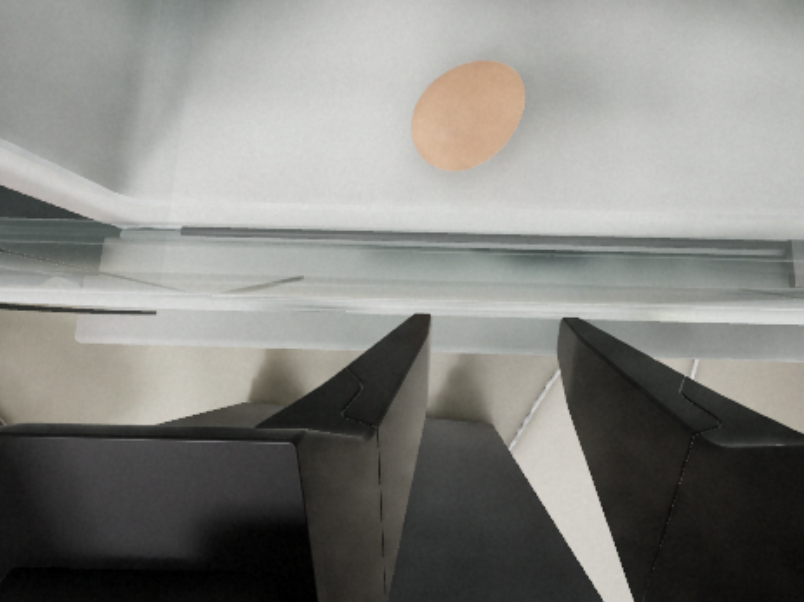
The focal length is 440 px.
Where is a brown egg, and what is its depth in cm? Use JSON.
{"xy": [459, 124], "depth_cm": 18.5}
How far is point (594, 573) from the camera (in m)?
0.844
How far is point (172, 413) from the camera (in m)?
0.885
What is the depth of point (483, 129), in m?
0.188
